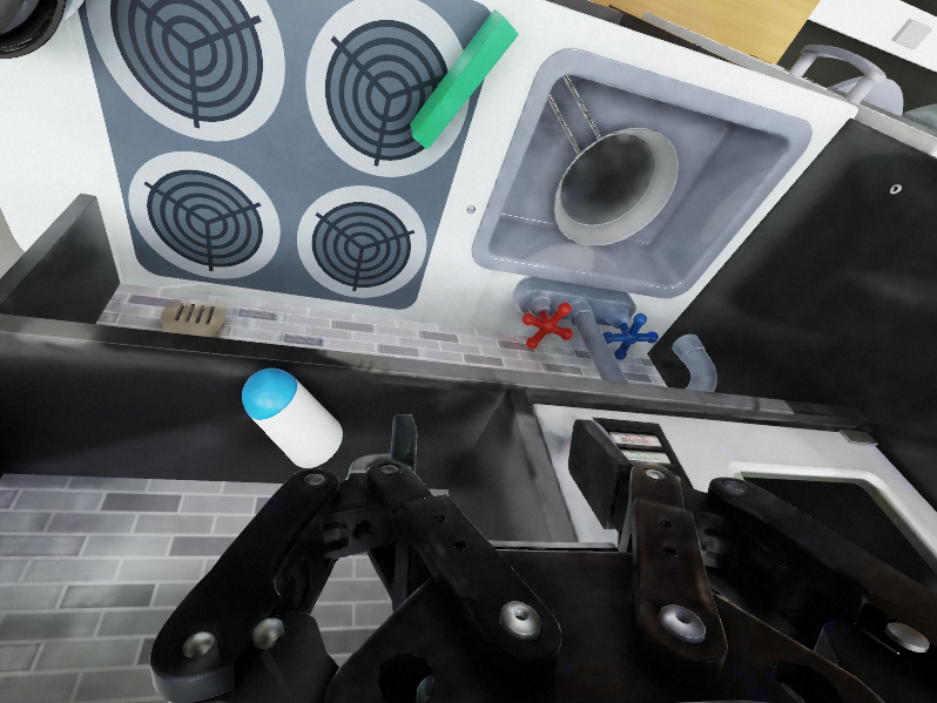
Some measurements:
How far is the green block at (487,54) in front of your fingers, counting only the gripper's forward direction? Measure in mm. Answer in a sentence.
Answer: The along-axis distance from the fingertips to the green block at (487,54) works out to 178 mm.
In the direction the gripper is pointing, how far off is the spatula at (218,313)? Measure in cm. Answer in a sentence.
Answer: The along-axis distance from the fingertips to the spatula at (218,313) works out to 25.3 cm.
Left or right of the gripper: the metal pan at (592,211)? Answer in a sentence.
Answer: Aligning the TCP with the metal pan at (592,211) requires a shift to the right.
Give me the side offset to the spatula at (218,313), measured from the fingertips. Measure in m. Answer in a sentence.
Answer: With respect to the gripper tips, the lateral displacement of the spatula at (218,313) is 0.209 m left.
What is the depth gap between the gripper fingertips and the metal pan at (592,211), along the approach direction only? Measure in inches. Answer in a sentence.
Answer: The fingertips would come level with the metal pan at (592,211) after a forward move of 14.0 in.
